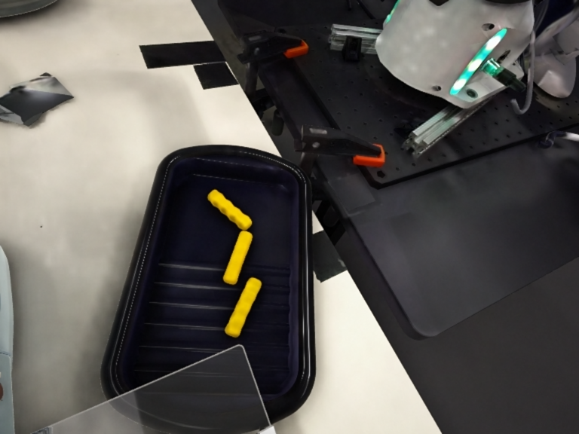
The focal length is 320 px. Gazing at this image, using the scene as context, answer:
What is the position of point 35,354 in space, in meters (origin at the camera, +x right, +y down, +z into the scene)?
(-0.190, 0.103, 0.239)

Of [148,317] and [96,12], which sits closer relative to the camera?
[148,317]

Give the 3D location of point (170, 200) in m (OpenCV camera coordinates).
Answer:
(-0.119, -0.016, 0.318)

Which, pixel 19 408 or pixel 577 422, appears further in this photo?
pixel 577 422

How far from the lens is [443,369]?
1043 millimetres

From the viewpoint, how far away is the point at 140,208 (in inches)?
12.41

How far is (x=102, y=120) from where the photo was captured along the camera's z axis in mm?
359

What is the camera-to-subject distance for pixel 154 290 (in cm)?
27.6

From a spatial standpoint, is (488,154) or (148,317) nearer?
(148,317)

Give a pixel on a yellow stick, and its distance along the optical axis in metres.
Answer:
[233, 329], 0.259 metres

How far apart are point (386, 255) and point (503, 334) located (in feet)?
3.696

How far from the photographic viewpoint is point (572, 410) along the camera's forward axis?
1.060 metres

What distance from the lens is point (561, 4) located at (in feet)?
1.601

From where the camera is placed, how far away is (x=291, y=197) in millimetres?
353

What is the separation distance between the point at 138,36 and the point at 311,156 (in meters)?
0.308

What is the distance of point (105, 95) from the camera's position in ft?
1.245

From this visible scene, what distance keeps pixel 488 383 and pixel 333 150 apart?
1112 mm

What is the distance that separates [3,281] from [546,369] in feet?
4.914
